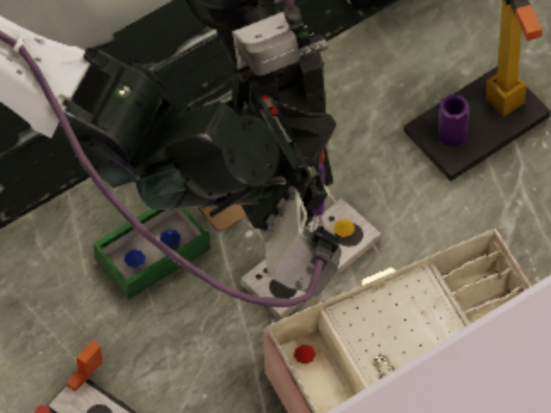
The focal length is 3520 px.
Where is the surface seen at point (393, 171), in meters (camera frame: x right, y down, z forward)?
(0.108, -0.032, 3.218)

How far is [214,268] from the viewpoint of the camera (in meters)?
3.165

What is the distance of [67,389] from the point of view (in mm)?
3082

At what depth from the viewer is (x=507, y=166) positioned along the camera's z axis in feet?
10.563

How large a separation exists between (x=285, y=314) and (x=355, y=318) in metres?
0.107

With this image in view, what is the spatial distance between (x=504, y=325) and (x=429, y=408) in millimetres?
73

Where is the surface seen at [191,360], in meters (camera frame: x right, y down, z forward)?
(-0.074, 0.136, 3.114)

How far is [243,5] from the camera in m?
3.033

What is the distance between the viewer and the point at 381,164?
3222mm

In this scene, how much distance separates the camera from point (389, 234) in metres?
3.182

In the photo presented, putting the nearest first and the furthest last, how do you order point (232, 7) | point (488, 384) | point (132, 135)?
point (488, 384) → point (132, 135) → point (232, 7)

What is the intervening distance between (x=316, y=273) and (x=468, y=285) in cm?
28.5

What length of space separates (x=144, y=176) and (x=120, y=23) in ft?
1.663

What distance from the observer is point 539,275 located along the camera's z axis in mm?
3157

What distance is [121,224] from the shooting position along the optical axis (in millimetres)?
3192

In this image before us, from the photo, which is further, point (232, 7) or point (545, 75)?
point (545, 75)

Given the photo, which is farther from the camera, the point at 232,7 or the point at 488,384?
the point at 232,7
